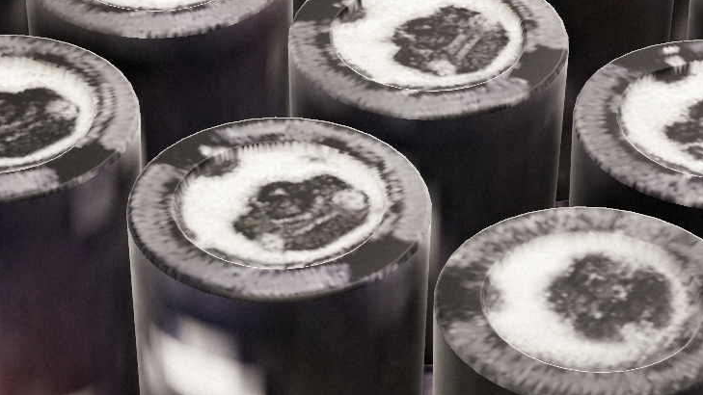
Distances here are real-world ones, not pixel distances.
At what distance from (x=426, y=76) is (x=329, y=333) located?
0.264 feet

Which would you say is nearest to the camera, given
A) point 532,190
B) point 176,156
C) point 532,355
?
point 532,355

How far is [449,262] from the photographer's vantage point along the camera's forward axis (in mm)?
552

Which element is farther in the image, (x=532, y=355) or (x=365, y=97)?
(x=365, y=97)

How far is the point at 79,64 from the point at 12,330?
61 millimetres

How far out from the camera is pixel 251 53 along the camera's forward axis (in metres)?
0.630

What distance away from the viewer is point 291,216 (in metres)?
0.567

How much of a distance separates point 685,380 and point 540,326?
3.2 centimetres

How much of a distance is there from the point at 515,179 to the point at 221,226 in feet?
0.256

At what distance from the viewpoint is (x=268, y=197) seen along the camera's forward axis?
57.2 centimetres

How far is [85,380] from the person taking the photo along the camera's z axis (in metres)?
0.605

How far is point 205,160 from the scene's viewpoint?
22.78 inches

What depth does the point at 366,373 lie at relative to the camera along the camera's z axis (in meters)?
0.562

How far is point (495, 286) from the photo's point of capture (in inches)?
21.62

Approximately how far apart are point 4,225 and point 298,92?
0.077 metres

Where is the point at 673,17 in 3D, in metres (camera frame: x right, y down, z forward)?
(0.083, -0.046, 0.725)

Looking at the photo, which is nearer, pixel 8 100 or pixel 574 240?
pixel 574 240

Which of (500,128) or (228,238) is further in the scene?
(500,128)

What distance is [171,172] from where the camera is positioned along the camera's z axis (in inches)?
22.63

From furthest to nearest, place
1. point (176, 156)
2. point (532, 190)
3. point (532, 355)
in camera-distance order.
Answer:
point (532, 190) > point (176, 156) > point (532, 355)

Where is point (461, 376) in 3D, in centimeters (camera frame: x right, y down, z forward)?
(2.1, 3.4, 53.2)

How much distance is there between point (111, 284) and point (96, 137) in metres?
0.033

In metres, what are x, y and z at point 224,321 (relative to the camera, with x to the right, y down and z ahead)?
(-0.025, 0.024, 0.548)
